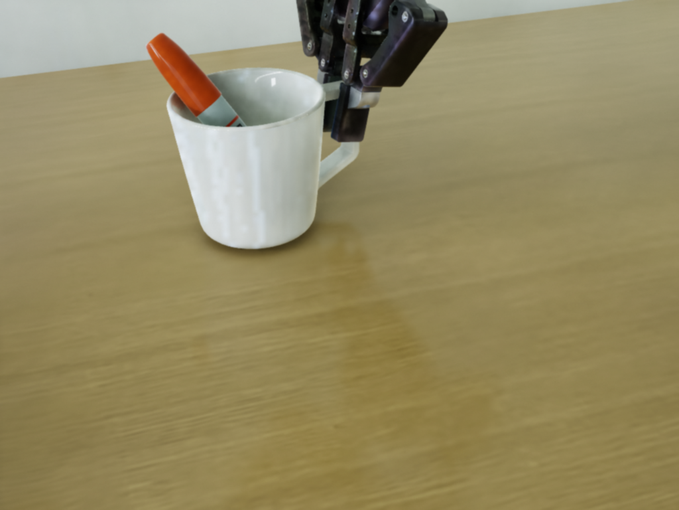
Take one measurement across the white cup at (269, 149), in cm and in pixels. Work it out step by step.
Physical size: about 11.7 cm
Edges: (247, 67), (293, 239)
Size in the image = sqrt((293 - 247)^2 + (239 - 67)^2) = 178 px
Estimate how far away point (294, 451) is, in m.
0.387
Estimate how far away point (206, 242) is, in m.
0.541
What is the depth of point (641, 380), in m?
0.420
